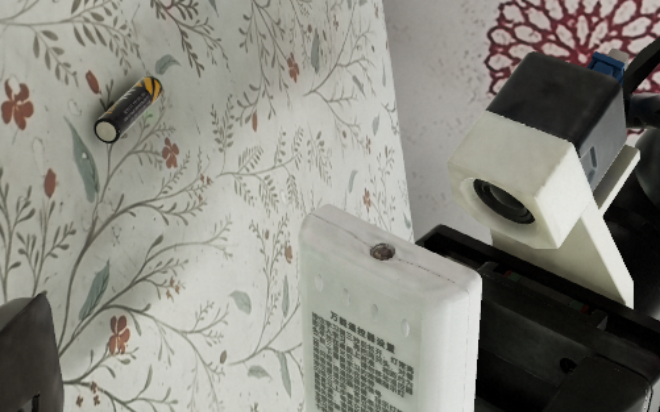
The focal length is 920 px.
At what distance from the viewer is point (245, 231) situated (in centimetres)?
46.9

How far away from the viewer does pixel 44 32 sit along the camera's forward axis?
0.32 m

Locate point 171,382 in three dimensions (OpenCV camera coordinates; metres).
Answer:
(-0.065, 0.073, 0.381)

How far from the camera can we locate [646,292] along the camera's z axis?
0.33 meters

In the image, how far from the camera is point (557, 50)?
0.83 meters

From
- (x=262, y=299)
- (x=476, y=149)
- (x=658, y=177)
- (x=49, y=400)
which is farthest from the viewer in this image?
(x=262, y=299)

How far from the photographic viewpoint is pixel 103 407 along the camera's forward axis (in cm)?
33.1

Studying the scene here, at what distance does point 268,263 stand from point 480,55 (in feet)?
1.41

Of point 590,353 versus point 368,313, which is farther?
point 590,353

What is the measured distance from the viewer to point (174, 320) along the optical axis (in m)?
0.39

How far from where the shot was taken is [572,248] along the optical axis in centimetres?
28.7

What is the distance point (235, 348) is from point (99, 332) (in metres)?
0.12

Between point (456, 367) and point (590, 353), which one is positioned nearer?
point (456, 367)

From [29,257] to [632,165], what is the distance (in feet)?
0.63

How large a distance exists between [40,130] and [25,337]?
0.710ft

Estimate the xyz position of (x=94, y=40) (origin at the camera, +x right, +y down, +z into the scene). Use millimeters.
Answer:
(-89, -62, 346)

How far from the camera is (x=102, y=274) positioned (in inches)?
13.30

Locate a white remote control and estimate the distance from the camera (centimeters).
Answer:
(368, 388), 23.2 centimeters
